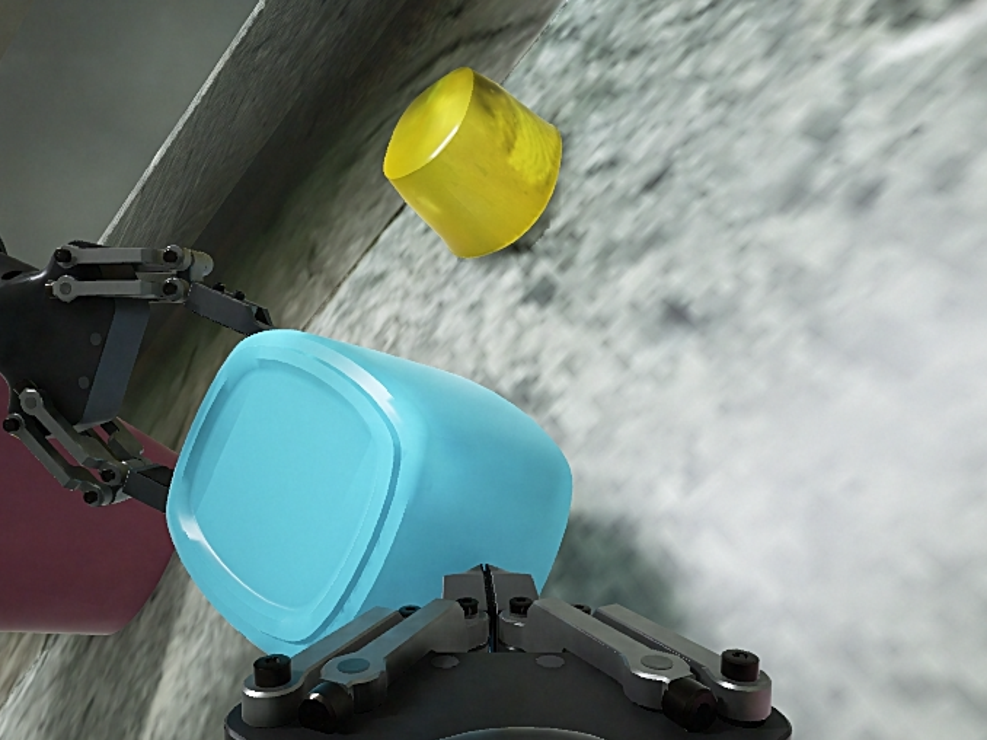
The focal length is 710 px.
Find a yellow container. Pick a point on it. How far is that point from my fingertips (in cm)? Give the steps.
Where the fingertips would meet: at (482, 568), depth ≈ 23.2 cm
Yellow container: at (484, 190), depth ≈ 42.0 cm
Forward = object depth - fingertip depth = 42.0 - 23.2 = 18.8 cm
Right of the fingertips ≈ 0.4 cm
Down from the fingertips ≈ -18.5 cm
Total distance = √(forward² + right² + down²) = √(18.8² + 0.4² + (-18.5)²) = 26.4 cm
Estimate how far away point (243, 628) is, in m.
0.23
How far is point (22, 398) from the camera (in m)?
0.30
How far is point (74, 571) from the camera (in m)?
0.55
